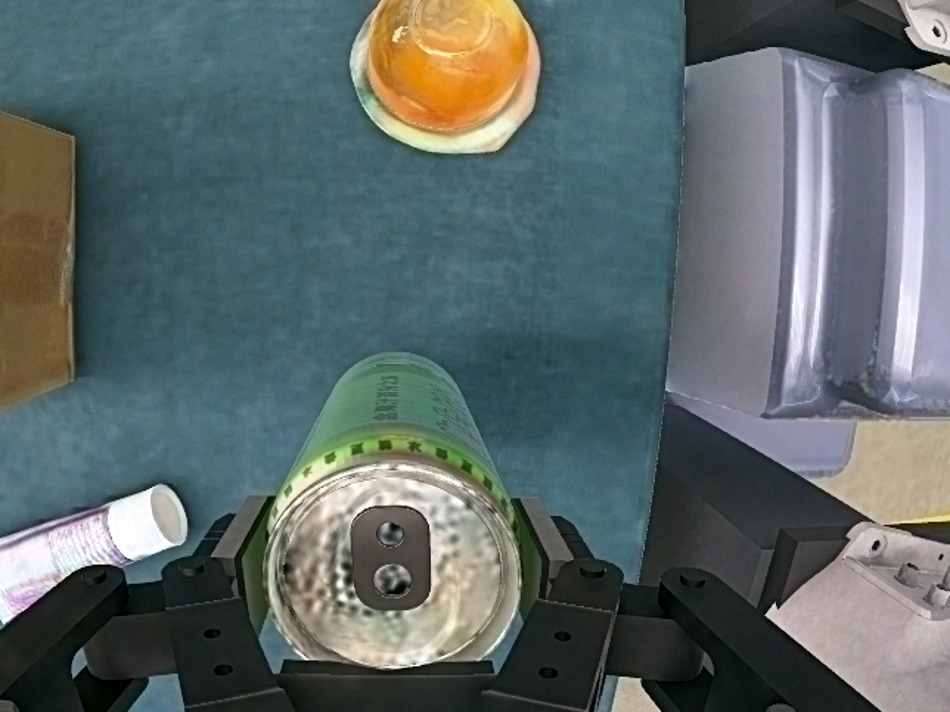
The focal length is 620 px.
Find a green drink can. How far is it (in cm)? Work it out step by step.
Location: (344, 577)
Endpoints: (270, 511), (514, 511)
Span in pixels = 514 − 270 = 244 px
True span ≈ 5.1 cm
Depth = focal length × true span ÷ span in pixels = 620 × 5.1 ÷ 244 = 13.0 cm
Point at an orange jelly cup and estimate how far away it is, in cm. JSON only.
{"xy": [453, 44], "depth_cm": 21.7}
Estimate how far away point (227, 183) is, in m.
0.28
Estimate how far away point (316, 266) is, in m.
0.29
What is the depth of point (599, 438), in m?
0.32
